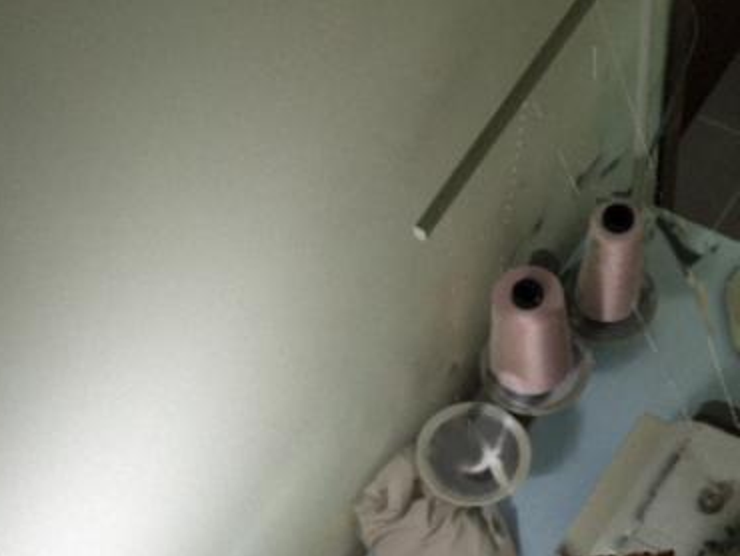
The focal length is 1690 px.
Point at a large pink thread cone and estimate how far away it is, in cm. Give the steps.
Pixel: (523, 341)
Edge pixels: (492, 330), (570, 330)
Span in the image = 570 − 492 = 78 px
Actual span ≈ 8.7 cm
Depth = focal length × actual span ÷ span in the image = 1690 × 8.7 ÷ 78 = 188.5 cm
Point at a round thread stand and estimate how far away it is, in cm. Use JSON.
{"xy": [481, 441], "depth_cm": 196.5}
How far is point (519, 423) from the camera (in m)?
1.967
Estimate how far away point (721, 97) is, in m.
3.146
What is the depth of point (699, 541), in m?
1.754
